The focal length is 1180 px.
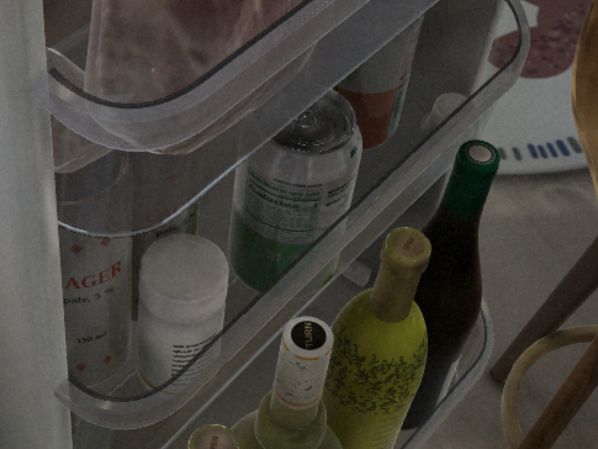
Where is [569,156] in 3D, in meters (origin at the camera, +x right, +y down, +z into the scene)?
(0.482, -0.122, 2.104)

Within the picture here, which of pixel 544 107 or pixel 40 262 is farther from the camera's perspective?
pixel 544 107

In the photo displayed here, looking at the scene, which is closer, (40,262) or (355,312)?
(40,262)

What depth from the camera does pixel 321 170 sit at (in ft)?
1.984

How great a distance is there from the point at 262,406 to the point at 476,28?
0.288 meters

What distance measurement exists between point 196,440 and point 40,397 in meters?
0.105

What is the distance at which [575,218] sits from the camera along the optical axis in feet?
6.603

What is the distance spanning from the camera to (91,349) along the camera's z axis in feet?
1.972

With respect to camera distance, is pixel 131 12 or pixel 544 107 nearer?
pixel 131 12

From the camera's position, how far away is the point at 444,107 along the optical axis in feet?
2.558

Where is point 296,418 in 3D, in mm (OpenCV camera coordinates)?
(-1, 114, 691)

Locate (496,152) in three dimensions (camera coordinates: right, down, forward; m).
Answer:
(0.126, -0.046, 0.752)

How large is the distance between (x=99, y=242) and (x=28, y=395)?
79 mm

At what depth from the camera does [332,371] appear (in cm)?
79.0

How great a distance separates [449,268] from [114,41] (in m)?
0.400

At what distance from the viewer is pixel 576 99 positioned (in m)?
1.294

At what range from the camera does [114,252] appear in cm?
55.5

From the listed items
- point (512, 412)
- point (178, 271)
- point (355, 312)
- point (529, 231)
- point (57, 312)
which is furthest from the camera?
point (529, 231)

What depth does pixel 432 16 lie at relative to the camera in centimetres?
79.9

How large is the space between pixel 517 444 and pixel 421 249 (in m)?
0.839

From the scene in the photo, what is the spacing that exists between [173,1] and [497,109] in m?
1.755

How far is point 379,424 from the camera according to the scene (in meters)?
0.811

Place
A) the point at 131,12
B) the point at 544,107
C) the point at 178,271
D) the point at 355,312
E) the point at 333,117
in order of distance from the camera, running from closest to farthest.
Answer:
the point at 131,12 < the point at 178,271 < the point at 333,117 < the point at 355,312 < the point at 544,107
